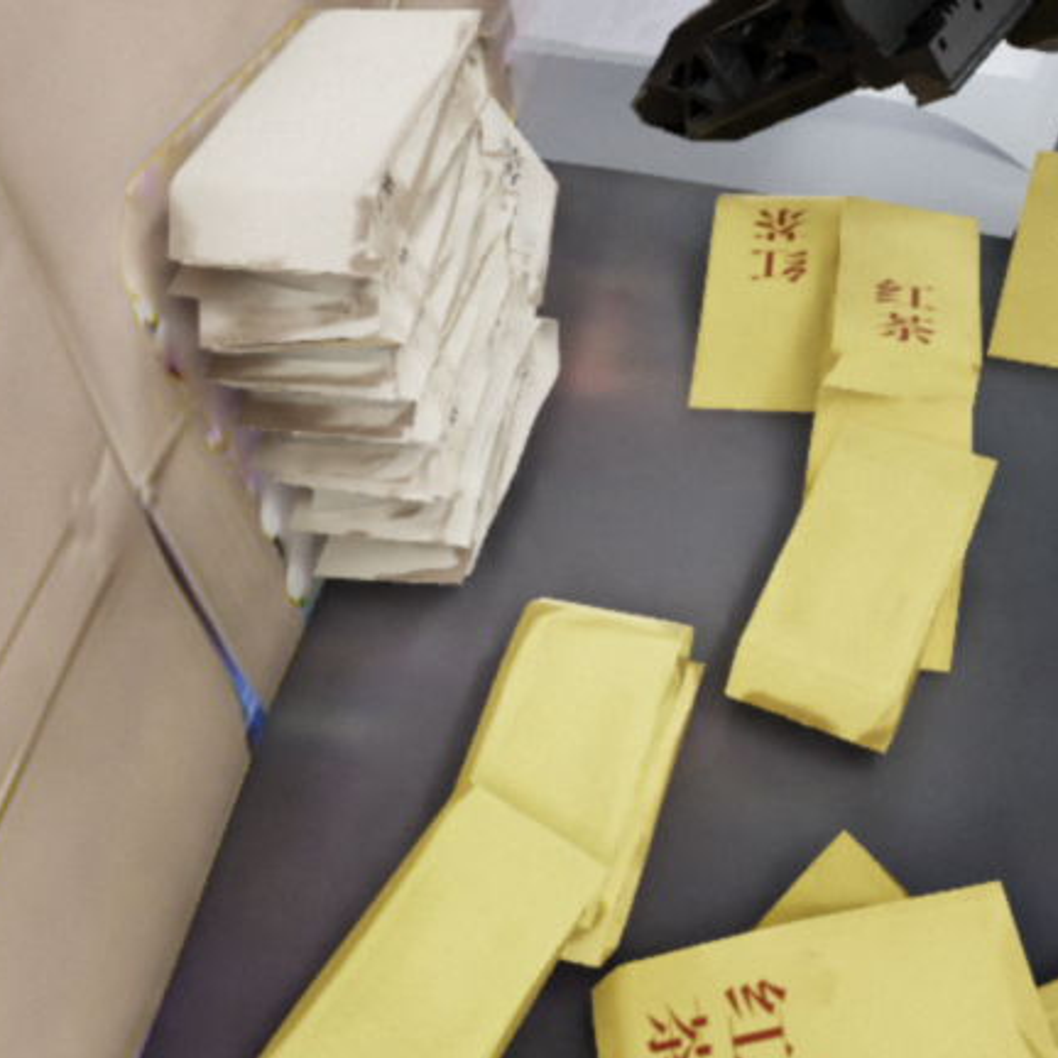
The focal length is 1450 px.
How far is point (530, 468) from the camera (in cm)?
58.9
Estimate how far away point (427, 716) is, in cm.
52.0
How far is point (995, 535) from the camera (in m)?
0.535
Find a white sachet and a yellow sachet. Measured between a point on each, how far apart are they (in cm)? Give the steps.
White sachet: pixel (341, 79), depth: about 43.9 cm
Yellow sachet: pixel (417, 990), depth: about 42.2 cm
Difference in the image plane: about 27.2 cm
Depth difference = 43.9 - 42.2 = 1.7 cm
Distance = sqrt(difference in the image plane^2 + depth difference^2) = sqrt(27.2^2 + 1.7^2) = 27.3 cm
